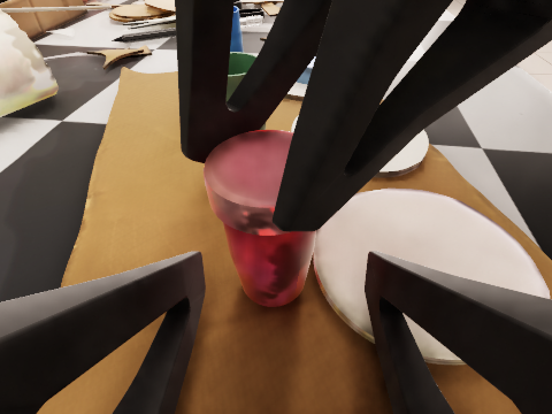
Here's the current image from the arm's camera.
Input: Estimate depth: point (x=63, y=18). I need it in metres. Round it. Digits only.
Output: 0.36
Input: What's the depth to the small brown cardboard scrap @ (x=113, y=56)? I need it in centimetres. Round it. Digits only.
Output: 27
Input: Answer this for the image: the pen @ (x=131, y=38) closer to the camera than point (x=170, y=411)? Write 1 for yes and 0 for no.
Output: 0
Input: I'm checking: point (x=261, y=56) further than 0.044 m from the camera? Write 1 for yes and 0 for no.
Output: 1
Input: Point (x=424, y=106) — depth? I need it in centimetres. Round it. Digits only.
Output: 6
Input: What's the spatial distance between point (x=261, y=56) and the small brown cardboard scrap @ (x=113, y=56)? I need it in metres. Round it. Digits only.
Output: 0.24
